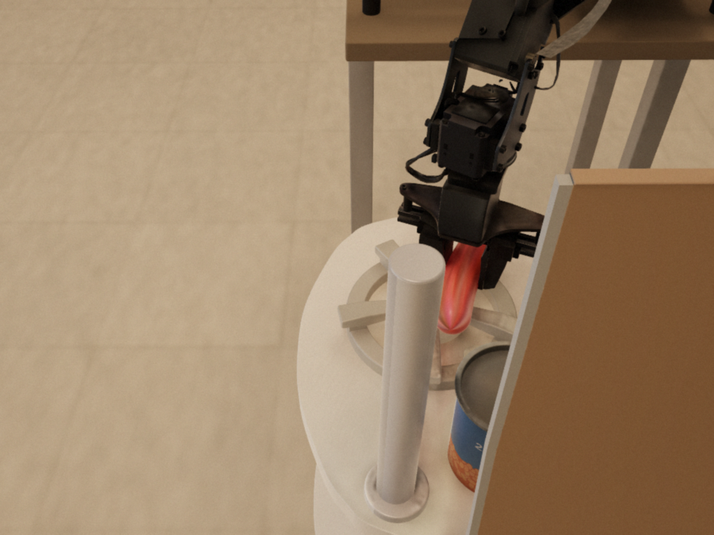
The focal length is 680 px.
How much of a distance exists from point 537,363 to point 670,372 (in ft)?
0.133

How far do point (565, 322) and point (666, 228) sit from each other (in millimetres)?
38

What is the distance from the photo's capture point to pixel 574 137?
1123 millimetres

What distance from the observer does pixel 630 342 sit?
196mm

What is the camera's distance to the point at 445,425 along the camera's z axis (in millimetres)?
465

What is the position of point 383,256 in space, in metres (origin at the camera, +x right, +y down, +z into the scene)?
(0.021, -0.009, 0.546)

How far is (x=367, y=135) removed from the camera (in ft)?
2.834

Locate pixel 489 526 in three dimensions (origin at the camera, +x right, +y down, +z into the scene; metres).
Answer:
(0.052, 0.102, 0.270)

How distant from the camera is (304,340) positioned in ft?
1.694

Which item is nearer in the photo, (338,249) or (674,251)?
(674,251)

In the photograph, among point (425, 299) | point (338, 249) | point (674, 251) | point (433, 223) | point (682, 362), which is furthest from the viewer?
point (338, 249)

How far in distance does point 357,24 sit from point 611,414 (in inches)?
20.80

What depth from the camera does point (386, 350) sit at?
0.322 metres

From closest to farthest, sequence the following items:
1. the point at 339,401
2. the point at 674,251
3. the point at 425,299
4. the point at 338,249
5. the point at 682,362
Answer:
the point at 674,251 → the point at 682,362 → the point at 425,299 → the point at 339,401 → the point at 338,249

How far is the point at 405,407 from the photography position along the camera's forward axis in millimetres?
343

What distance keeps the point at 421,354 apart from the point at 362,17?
45.6cm

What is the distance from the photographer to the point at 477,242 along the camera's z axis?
16.35 inches

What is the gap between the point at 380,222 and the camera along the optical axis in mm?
607

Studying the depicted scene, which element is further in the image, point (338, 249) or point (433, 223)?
point (338, 249)

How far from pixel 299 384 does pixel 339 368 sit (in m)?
0.032

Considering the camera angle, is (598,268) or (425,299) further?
(425,299)

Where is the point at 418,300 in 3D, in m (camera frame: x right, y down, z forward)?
(0.025, 0.014, 0.285)

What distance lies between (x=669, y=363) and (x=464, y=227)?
8.44 inches
